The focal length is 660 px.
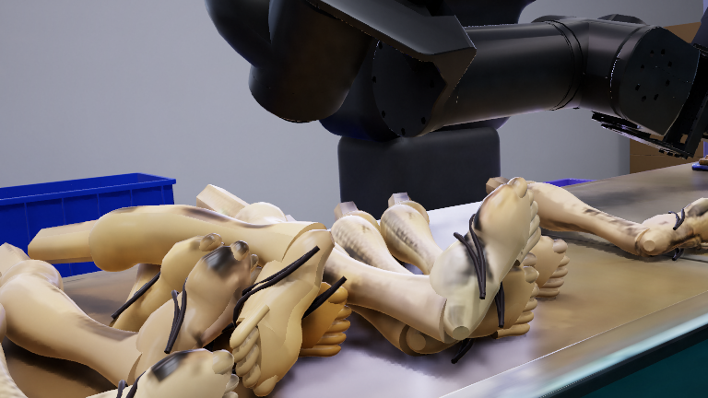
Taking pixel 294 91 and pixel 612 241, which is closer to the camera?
pixel 612 241

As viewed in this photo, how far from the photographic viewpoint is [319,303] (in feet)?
0.872

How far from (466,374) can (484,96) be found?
0.912 feet

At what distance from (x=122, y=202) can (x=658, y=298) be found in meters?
1.905

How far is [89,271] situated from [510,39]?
5.881ft

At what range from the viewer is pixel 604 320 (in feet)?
1.022

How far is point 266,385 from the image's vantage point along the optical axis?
0.815 ft

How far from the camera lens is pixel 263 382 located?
0.248m

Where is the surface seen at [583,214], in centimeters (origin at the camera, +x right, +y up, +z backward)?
(16.0, -1.1, -45.8)

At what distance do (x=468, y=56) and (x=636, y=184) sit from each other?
0.390m

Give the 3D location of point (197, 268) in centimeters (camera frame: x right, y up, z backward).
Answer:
(-6.2, -2.7, -26.0)

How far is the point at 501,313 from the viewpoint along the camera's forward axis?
25.5cm

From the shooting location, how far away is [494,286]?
252 millimetres

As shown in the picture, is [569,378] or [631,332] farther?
[631,332]

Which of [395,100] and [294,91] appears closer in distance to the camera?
[294,91]

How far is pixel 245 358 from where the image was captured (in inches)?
9.54

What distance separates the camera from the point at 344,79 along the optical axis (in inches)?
18.37
